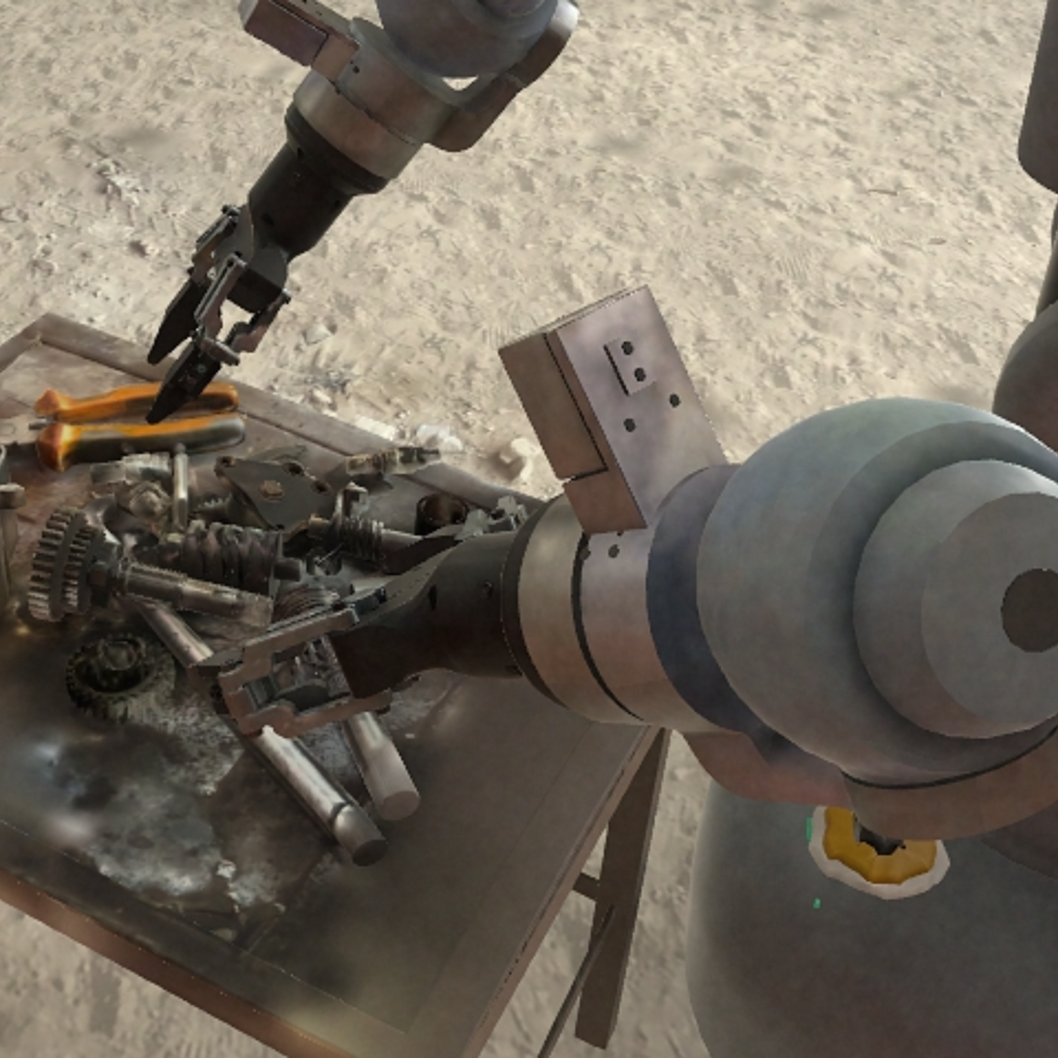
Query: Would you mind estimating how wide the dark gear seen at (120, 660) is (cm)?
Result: ~5.6 cm.
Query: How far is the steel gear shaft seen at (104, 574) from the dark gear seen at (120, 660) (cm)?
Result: ~4.6 cm.
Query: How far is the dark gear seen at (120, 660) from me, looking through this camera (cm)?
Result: ~81.9 cm.
